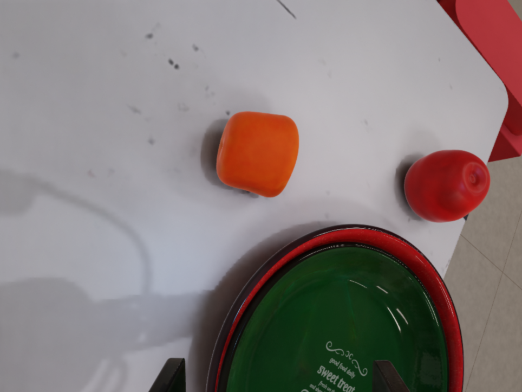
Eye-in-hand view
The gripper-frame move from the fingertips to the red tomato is 15 cm to the right, 8 cm up and 17 cm forward.
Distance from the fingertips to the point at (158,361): 13 cm.
